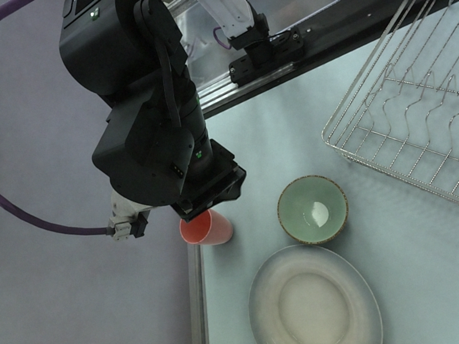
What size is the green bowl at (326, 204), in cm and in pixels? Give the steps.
Actual size ≈ 12.1 cm
Edges: (277, 209), (348, 209)
Apparent size = 348 - 277 = 71 px
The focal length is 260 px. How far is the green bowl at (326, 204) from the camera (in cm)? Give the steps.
Depth = focal length × actual size / apparent size = 260 × 12.1 / 71 = 44.3 cm
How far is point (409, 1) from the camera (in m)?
0.546
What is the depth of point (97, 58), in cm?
19.1
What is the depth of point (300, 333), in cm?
44.3
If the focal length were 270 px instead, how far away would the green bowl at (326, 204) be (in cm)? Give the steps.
Depth = focal length × actual size / apparent size = 270 × 12.1 / 71 = 46.0 cm
